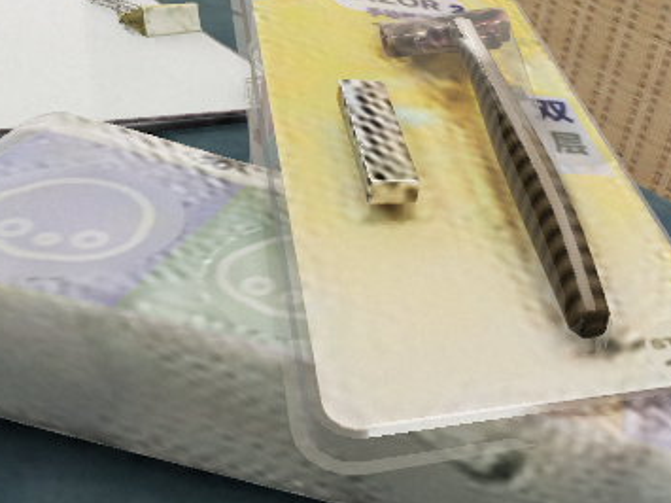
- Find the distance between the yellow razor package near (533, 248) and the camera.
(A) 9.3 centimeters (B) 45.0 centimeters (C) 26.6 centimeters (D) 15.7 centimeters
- D
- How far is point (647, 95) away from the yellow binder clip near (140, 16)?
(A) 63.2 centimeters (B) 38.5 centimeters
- A
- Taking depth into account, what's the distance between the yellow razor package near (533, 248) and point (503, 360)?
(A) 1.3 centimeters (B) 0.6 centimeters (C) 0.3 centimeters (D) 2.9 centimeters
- D
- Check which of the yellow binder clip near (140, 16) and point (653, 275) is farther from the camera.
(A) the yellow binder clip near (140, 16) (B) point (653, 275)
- A
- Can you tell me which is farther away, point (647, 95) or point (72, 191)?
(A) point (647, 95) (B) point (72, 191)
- A
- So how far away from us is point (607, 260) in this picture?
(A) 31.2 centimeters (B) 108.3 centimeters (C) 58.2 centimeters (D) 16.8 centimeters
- D
